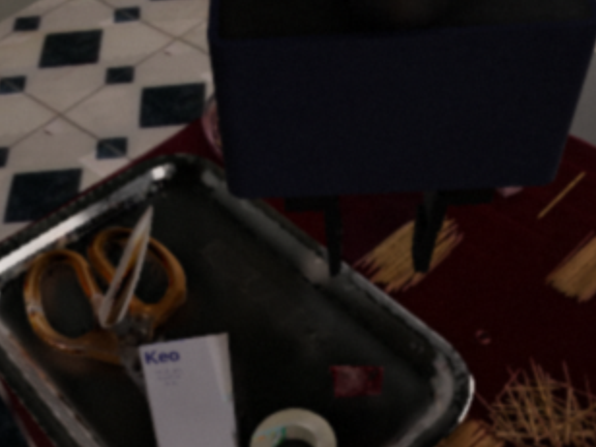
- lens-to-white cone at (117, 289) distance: 48.4 cm
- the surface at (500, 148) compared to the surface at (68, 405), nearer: The surface at (500, 148)
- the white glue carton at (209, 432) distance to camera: 44.0 cm
